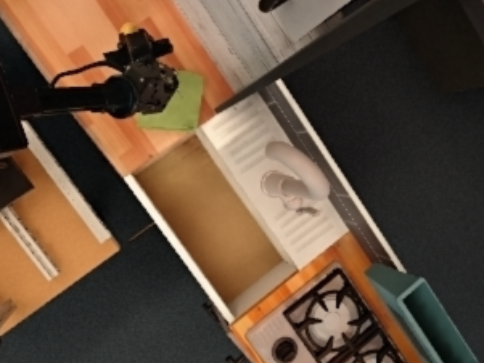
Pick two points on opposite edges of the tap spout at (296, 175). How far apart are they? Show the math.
Actual size ≈ 10.5 cm
Endpoints: (266, 146), (321, 200)
Size in the image = √((321 - 266)² + (200 - 146)²) = 77 px
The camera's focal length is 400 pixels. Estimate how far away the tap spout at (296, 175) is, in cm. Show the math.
Depth = focal length · actual size / size in the image = 400 · 10.5 / 77 = 54.5 cm
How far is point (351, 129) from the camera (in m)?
1.387
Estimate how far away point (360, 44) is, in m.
1.394
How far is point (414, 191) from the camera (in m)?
1.436
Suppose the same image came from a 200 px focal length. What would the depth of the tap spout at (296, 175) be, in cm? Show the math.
Depth = focal length · actual size / size in the image = 200 · 10.5 / 77 = 27.3 cm
